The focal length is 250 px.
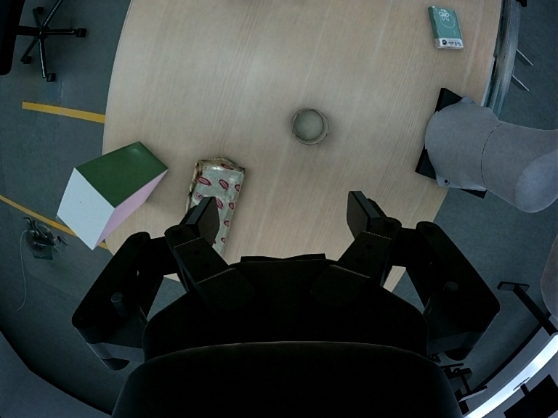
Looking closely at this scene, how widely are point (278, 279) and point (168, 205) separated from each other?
440 mm

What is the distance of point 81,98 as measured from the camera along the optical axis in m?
0.971

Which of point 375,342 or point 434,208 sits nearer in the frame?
point 375,342

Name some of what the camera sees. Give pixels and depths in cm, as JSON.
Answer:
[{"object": "office chair", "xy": [83, 31], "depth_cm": 78.6}]

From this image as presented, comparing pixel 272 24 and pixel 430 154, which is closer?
pixel 272 24

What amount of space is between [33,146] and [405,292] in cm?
263.6

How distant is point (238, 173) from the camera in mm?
407

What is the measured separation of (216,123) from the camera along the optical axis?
15.79 inches

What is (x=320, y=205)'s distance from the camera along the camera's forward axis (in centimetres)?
46.2

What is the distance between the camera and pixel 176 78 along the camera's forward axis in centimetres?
36.6

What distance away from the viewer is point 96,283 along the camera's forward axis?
0.074 m

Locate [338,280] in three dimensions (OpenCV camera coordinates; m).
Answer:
(0.016, 0.019, 0.065)

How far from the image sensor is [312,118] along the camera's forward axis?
0.394m

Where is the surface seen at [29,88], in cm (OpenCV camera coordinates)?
(-155.1, -75.2, 89.8)

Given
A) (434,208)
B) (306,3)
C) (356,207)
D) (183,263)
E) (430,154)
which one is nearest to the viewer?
(183,263)

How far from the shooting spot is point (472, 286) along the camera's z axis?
0.210 feet

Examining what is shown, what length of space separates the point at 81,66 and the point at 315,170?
4.503 ft
